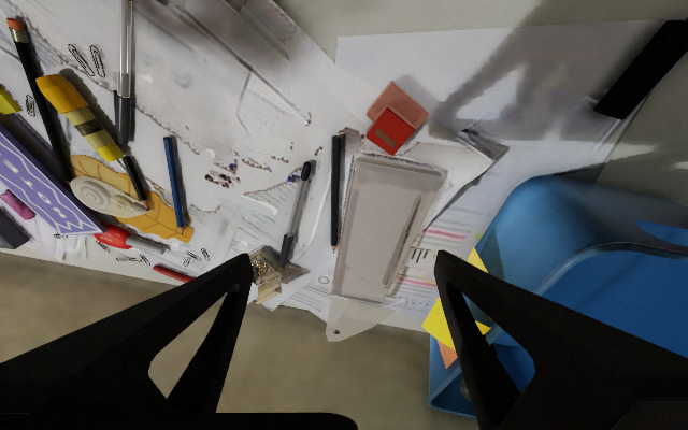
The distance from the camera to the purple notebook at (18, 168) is 26 centimeters.
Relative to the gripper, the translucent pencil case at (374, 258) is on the right.
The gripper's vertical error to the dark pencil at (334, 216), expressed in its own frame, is 5 centimeters down.
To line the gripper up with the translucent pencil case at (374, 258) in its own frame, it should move 3 centimeters to the right and 9 centimeters down.
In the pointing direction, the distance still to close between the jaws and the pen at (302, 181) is 12 centimeters.
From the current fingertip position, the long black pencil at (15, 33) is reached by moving 25 centimeters to the left, 10 centimeters up and 14 centimeters forward.
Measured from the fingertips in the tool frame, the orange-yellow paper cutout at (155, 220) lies 23 centimeters to the left, 8 centimeters down and 16 centimeters forward.
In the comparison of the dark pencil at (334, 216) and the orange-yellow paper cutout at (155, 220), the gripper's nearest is the dark pencil.
